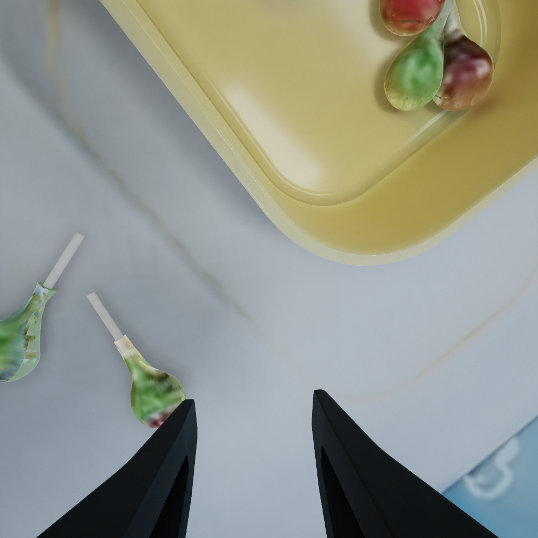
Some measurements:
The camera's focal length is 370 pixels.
From the fingertips, how far forward (along the gripper axis) is the green lollipop at (416, 73)?
(A) 0.042 meters (B) 0.093 meters (C) 0.019 meters (D) 0.204 meters
Answer:
B
How far are the fingers' ends from pixel (188, 62)?
(A) 0.147 meters (B) 0.070 meters
Answer:
A
Is pixel (349, 230) less than 0.06 meters from where the fingers end?
(A) No (B) Yes
Answer:
A
Need the left-right offset of the green lollipop at (416, 73) wrt the fingertips.
(A) left: 0.072 meters (B) right: 0.072 meters
Answer:
B
